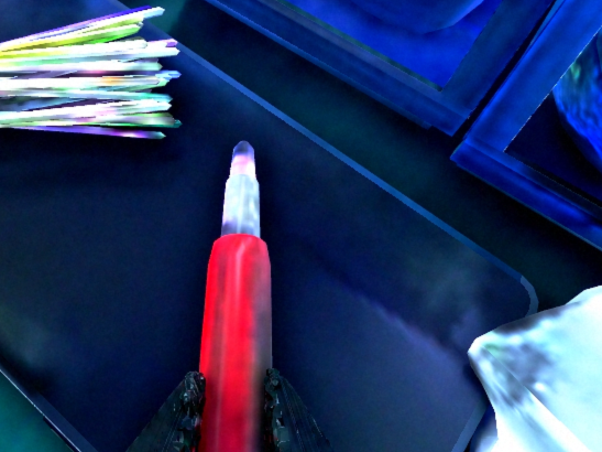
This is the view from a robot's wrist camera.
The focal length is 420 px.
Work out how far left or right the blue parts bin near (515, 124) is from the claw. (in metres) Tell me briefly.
Best guess: 0.071m right.
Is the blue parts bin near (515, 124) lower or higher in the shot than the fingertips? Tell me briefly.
The blue parts bin near (515, 124) is higher in the shot.
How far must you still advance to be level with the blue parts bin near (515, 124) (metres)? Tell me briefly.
Around 0.029m to go.
